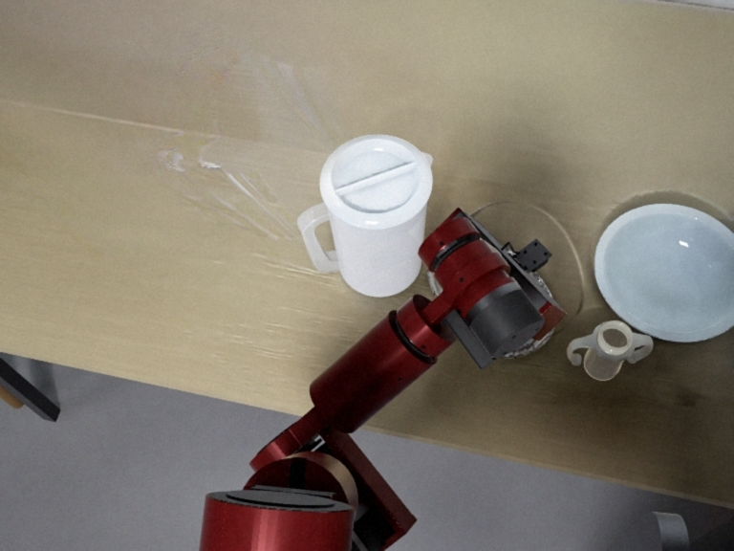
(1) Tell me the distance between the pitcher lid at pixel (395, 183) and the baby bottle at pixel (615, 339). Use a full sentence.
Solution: The pitcher lid at pixel (395, 183) and the baby bottle at pixel (615, 339) are 351 mm apart.
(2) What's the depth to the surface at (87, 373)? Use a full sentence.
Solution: The camera is separated from the surface at (87, 373) by 1959 mm.
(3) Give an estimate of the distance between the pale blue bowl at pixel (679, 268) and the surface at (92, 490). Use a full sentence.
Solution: In the real scene, the pale blue bowl at pixel (679, 268) and the surface at (92, 490) are separated by 1311 mm, point to point.
